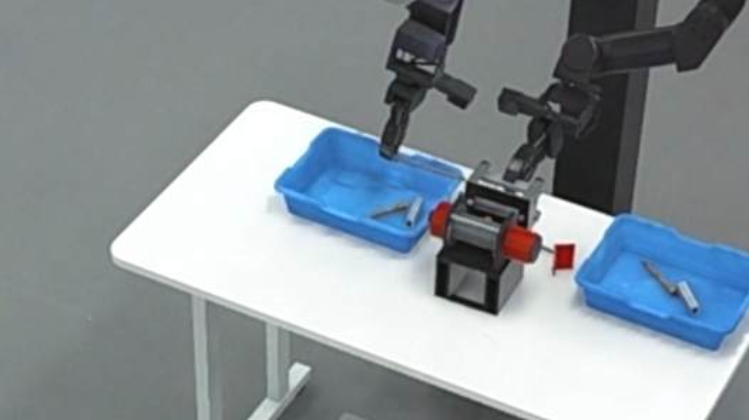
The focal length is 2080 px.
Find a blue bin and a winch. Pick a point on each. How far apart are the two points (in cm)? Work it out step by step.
Blue bin: pixel (704, 271), depth: about 403.7 cm
Winch: pixel (466, 224), depth: about 387.1 cm
Difference across the image: about 47.0 cm
Depth difference = 403.7 - 387.1 = 16.6 cm
Straight-line distance = sqrt(difference across the image^2 + depth difference^2) = sqrt(47.0^2 + 16.6^2) = 49.8 cm
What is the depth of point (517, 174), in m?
3.963
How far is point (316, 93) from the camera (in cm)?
572.9
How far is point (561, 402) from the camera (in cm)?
377.2
